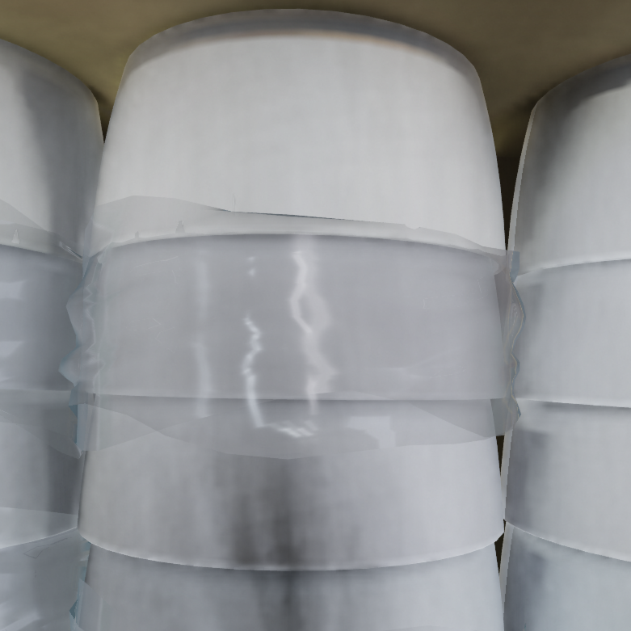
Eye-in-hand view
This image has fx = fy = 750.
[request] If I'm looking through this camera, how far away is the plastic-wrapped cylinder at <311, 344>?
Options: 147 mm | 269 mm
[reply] 147 mm
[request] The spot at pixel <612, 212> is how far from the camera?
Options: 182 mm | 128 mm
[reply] 182 mm
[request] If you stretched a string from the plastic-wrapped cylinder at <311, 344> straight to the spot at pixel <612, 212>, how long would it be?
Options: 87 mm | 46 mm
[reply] 87 mm
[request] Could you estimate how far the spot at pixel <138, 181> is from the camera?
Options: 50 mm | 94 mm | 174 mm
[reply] 174 mm
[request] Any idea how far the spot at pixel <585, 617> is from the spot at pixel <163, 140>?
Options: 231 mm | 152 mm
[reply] 152 mm
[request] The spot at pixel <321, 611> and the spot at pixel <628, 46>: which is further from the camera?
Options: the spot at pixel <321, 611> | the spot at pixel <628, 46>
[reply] the spot at pixel <628, 46>
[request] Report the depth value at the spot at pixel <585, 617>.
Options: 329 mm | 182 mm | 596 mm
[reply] 182 mm
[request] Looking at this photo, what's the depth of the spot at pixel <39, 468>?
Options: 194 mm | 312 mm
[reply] 194 mm
